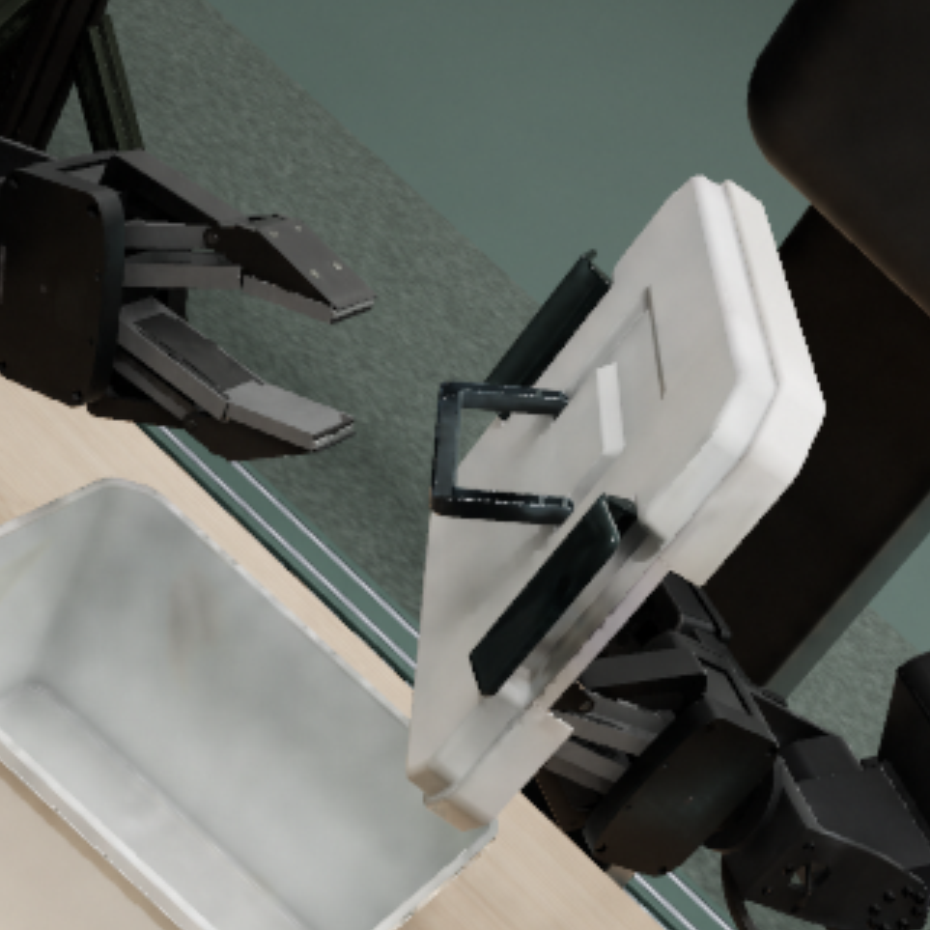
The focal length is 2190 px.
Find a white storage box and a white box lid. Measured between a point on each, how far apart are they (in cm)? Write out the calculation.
White storage box: at (97, 670), depth ≈ 102.4 cm
White box lid: at (682, 366), depth ≈ 69.1 cm
Offset across the image ≈ 27.6 cm
Depth offset = 102.4 − 69.1 = 33.3 cm
Distance = √(offset across the image² + depth offset²) = √(27.6² + 33.3²) = 43.3 cm
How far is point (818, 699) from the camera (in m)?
2.576
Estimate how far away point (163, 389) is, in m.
0.795
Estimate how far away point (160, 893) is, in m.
0.829
